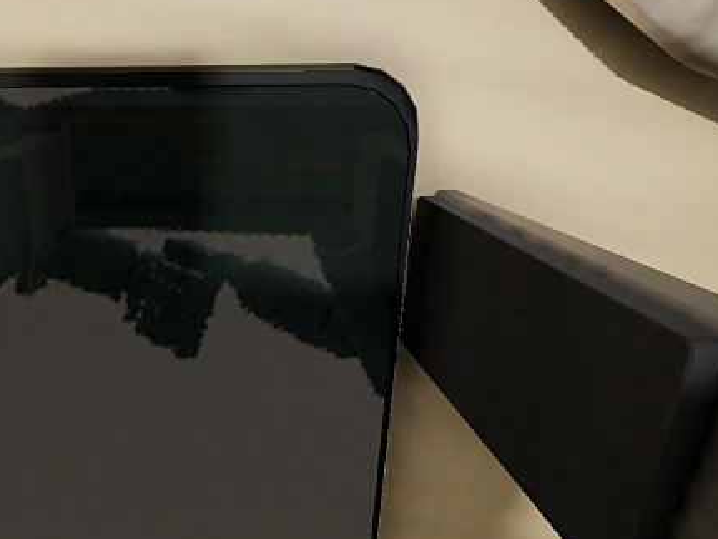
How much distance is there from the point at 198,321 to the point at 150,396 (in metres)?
0.02

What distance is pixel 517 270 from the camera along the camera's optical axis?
0.07m

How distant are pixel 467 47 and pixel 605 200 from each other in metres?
0.04

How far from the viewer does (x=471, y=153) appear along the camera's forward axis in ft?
0.33

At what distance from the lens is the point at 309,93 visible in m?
0.08

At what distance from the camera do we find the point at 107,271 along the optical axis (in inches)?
3.17

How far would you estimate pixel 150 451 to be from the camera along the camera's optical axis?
9.6 cm

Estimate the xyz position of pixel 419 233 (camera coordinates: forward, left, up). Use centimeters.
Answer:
(9.9, -0.8, 0.6)

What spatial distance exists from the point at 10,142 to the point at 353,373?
0.231 ft

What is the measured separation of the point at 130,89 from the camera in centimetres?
7.1

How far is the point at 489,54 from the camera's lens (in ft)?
0.31

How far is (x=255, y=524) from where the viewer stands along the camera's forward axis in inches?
4.24

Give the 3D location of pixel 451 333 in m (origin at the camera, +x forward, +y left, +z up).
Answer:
(0.090, -0.011, -0.009)

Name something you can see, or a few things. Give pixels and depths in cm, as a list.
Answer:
- black phone (233,326): 9.0 cm
